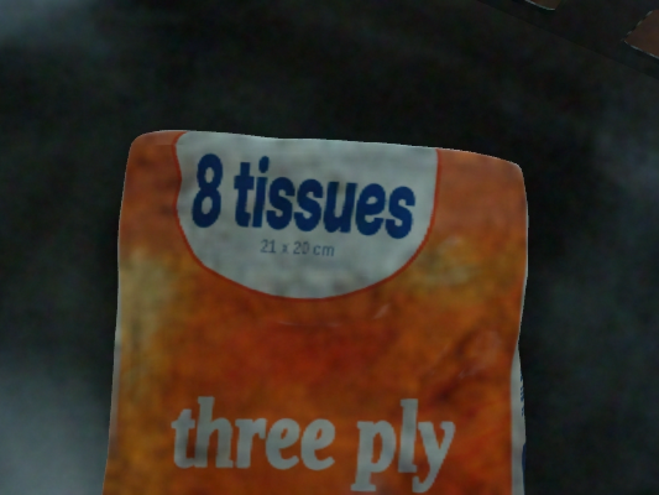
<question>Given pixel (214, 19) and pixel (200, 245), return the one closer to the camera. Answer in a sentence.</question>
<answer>The nearer one is pixel (200, 245).</answer>
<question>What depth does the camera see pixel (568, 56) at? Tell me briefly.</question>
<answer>Depth: 123mm.</answer>
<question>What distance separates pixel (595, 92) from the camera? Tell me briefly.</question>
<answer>127mm or so.</answer>
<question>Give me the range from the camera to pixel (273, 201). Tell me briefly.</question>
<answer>109mm from the camera.</answer>
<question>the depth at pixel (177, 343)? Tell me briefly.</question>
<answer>Estimated at 111mm.</answer>
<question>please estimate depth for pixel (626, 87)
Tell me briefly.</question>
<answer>Roughly 124mm.</answer>
